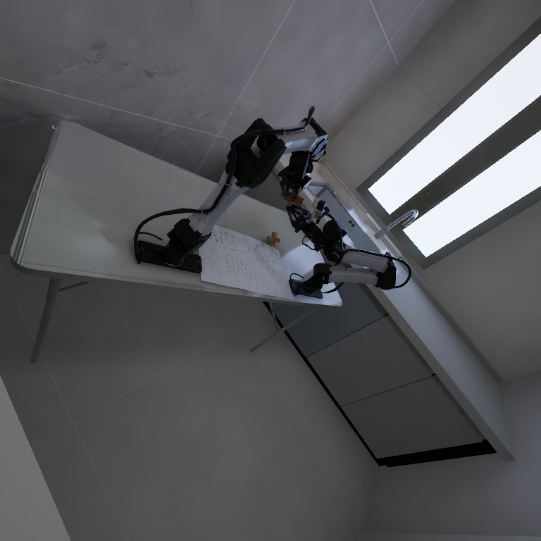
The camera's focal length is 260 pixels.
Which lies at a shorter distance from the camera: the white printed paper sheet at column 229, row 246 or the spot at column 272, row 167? spot at column 272, row 167
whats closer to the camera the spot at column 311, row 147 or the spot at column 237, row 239 spot at column 311, row 147
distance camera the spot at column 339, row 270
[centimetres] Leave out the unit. 110.2
